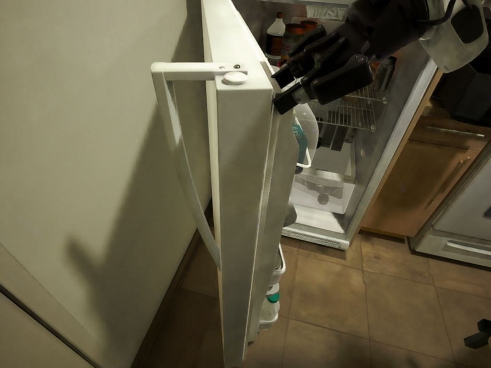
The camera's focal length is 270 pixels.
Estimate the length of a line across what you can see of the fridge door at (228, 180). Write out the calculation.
Real span ≈ 24.2 cm
Edge pixels: (183, 192), (312, 159)
Apparent span = √((312 − 183)² + (192 − 159)²) = 133 px
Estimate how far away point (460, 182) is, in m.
1.210
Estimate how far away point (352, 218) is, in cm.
137.6
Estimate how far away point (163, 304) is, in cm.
121.5
